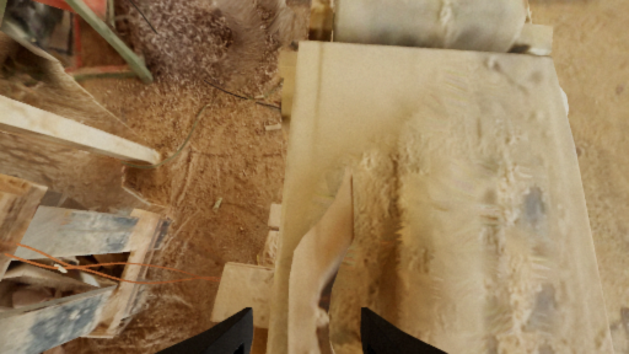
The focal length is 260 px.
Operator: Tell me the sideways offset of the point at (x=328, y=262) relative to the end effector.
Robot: Right: 0.012 m.
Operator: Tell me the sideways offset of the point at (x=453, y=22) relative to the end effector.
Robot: Right: 0.123 m.
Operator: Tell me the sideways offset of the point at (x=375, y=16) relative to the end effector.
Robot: Right: 0.056 m.
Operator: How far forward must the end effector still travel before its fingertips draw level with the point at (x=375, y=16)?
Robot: 0.128 m.
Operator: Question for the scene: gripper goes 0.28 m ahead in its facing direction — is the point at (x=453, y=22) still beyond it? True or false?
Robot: False.
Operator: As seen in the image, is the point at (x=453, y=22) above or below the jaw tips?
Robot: Above.
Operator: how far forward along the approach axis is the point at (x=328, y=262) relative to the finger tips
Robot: 0.034 m.
